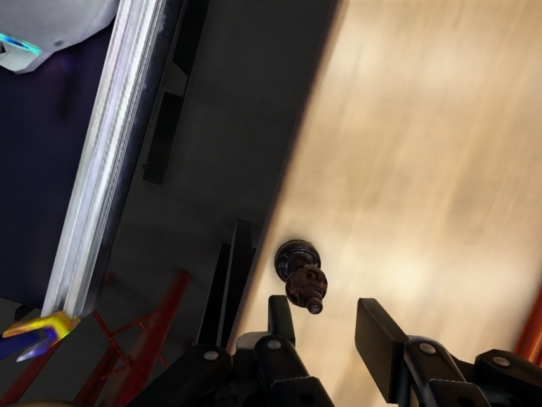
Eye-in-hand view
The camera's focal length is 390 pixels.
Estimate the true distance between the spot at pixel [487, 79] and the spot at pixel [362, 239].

116 mm

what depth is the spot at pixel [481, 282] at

252 mm

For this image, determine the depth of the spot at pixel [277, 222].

238 mm

